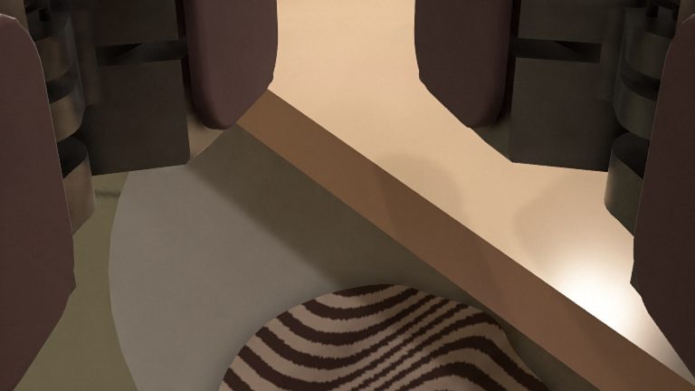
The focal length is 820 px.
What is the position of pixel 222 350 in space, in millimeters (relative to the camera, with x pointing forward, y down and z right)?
(381, 72, -58)

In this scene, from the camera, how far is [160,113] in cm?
11.0

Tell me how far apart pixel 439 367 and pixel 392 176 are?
19.2cm

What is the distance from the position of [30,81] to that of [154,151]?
4.2cm

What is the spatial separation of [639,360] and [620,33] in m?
0.091

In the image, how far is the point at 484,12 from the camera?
0.110 metres

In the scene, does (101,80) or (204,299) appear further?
(204,299)

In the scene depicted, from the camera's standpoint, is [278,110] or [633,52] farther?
[278,110]

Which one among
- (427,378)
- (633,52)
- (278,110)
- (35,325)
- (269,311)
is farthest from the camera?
(269,311)

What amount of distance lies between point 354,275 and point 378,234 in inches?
1.07

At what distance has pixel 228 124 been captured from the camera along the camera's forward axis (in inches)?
4.73

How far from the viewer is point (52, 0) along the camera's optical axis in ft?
0.330

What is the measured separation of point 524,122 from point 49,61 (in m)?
0.061

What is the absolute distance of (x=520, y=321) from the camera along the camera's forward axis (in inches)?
7.62

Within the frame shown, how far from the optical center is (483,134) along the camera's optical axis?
0.398ft

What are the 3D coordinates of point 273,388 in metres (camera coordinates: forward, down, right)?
(0.349, 0.082, -0.031)

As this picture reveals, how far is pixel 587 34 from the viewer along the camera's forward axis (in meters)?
0.104

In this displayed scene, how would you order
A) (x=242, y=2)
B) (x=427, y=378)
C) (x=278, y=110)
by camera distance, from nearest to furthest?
(x=242, y=2) → (x=278, y=110) → (x=427, y=378)

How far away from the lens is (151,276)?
403 mm

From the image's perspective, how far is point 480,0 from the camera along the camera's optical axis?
11.0 cm

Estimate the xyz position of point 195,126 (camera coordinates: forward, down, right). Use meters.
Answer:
(0.115, -0.010, -0.021)

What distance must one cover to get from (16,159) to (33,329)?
1.5 centimetres
